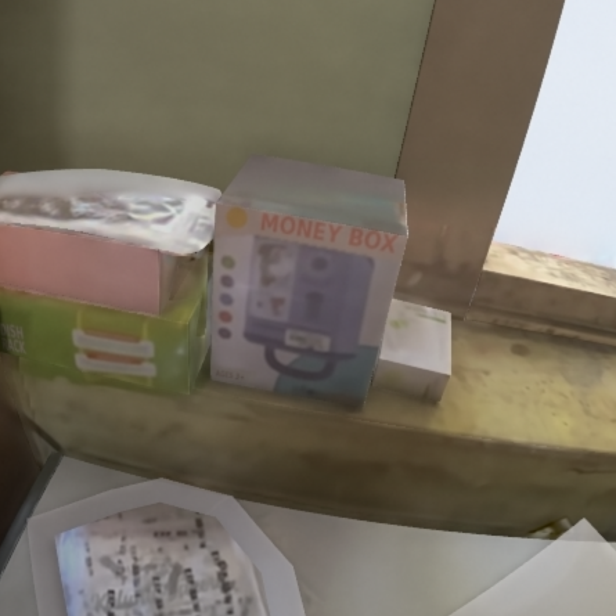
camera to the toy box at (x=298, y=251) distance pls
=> The camera is 0.362 m from the toy box at (x=298, y=251).
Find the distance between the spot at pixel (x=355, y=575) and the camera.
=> I'd estimate 0.371 m.
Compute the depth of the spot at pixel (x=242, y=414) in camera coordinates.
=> About 0.439 m.
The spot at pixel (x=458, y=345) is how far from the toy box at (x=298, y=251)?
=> I get 0.239 m.
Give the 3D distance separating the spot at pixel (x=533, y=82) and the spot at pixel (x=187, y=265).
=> It comes to 0.329 m.
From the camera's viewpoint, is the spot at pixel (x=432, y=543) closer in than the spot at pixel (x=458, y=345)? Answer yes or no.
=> Yes.
